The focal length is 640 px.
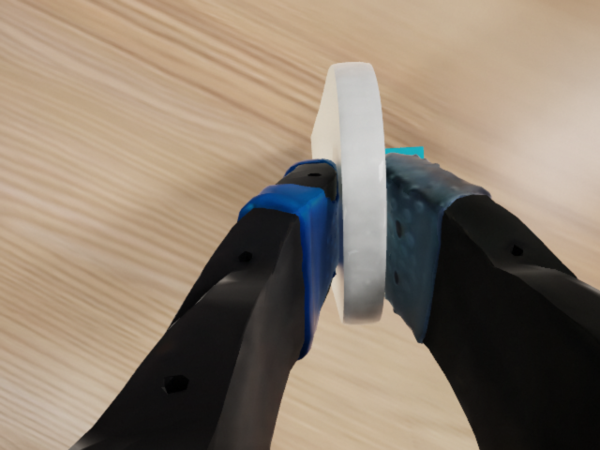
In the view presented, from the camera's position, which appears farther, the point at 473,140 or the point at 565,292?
the point at 473,140

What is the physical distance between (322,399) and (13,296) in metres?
0.134

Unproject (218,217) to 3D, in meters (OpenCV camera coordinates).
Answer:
(-0.033, -0.003, 0.257)

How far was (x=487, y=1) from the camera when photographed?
24.8cm

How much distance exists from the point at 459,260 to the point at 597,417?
3.2 centimetres

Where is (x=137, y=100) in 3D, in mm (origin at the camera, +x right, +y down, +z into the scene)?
(-66, -50, 257)

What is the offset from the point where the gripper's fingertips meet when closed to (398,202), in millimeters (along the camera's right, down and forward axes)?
(6, 8, -25)

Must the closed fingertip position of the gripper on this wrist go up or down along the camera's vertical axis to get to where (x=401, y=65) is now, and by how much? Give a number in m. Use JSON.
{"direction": "up", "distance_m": 0.052}

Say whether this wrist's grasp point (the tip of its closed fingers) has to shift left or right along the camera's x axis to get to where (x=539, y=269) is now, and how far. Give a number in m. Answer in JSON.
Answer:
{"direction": "right", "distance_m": 0.019}

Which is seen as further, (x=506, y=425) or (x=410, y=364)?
(x=410, y=364)

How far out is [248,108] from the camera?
25.4 cm

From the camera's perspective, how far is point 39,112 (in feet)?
0.849

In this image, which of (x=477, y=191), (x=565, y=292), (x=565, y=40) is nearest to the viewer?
(x=565, y=292)

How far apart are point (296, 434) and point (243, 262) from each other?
19.4cm

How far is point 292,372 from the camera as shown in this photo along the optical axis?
25.8cm

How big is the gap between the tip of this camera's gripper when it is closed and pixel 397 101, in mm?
138

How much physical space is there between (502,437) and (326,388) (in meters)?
0.177

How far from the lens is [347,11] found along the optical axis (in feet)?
0.823

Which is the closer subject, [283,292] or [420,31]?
[283,292]

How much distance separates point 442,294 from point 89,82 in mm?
204

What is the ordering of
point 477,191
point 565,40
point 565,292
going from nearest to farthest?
1. point 565,292
2. point 477,191
3. point 565,40

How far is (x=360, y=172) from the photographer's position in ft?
0.305

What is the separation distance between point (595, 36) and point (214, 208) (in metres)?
0.164

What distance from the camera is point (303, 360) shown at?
25.7cm

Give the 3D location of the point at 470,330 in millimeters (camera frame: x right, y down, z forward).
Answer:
(24, 15, 91)

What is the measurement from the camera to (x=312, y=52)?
0.252m

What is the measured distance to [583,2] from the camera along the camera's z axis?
24.6 cm
